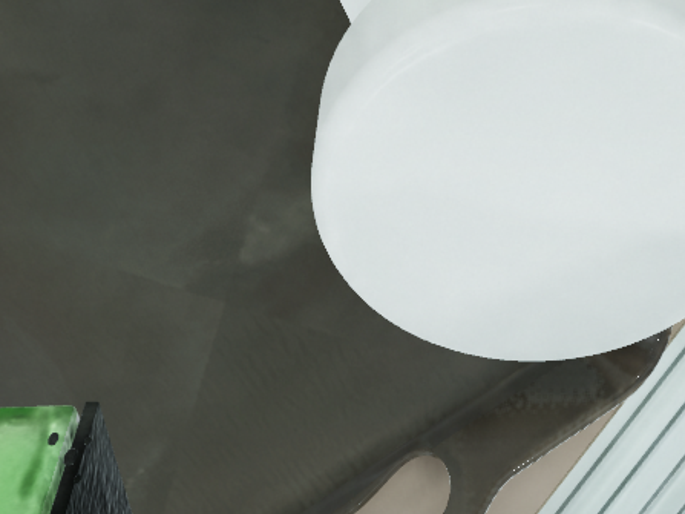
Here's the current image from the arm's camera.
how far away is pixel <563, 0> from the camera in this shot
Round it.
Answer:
0.10 metres
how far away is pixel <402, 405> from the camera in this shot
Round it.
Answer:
0.39 metres
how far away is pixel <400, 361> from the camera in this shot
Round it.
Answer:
0.39 metres
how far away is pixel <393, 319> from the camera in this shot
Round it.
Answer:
0.13 metres
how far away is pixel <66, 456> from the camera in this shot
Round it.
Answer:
0.08 metres
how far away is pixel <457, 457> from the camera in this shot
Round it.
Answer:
0.40 metres
